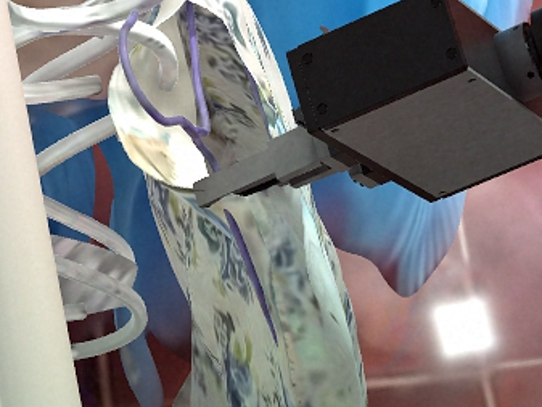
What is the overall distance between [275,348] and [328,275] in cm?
10.2

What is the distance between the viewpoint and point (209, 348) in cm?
153.2

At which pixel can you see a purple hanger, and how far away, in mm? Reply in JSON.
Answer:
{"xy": [145, 105], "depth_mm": 1280}

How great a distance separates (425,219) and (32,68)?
455 mm

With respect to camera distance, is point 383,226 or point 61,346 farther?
point 383,226

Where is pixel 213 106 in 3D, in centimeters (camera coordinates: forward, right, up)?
(176.5, -3.8, 6.3)

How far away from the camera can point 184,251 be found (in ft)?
5.031

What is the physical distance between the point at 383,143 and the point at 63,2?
614 millimetres

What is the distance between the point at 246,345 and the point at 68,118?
2.060 ft

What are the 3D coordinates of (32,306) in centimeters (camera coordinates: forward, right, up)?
(83.4, -7.4, -3.2)

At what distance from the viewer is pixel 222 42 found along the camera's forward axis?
5.491 ft

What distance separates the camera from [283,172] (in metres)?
1.332

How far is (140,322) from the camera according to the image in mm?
1739

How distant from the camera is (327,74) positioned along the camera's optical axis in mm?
1259

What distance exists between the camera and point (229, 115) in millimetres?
1765

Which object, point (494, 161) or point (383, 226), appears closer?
point (494, 161)

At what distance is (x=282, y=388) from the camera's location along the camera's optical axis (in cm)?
135.8

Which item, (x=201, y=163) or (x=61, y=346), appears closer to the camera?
(x=61, y=346)
